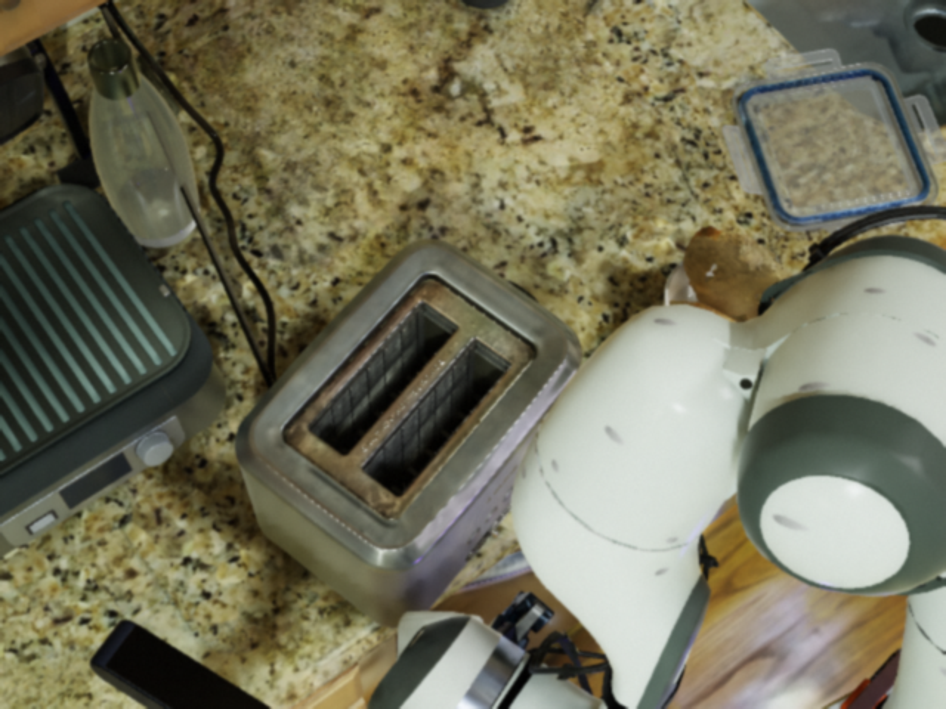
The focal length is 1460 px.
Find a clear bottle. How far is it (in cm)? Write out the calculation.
Position in the image: (150, 172)
Endpoints: (93, 156), (180, 128)
Apparent span = sqrt((180 - 93)**2 + (156 - 128)**2) = 91 px
Physical span ~ 8.1 cm
Depth = focal length * physical span / apparent span = 1460 * 8.1 / 91 = 130.0 cm
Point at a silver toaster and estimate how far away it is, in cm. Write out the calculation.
Position in the image: (441, 377)
Endpoints: (298, 562), (527, 291)
Apparent span = sqrt((527 - 298)**2 + (562 - 291)**2) = 355 px
Physical span ~ 29.8 cm
Depth = focal length * physical span / apparent span = 1460 * 29.8 / 355 = 122.6 cm
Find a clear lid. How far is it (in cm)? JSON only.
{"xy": [875, 142], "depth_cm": 149.5}
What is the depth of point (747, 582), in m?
2.239
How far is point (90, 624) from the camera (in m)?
1.261
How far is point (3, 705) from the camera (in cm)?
123.0
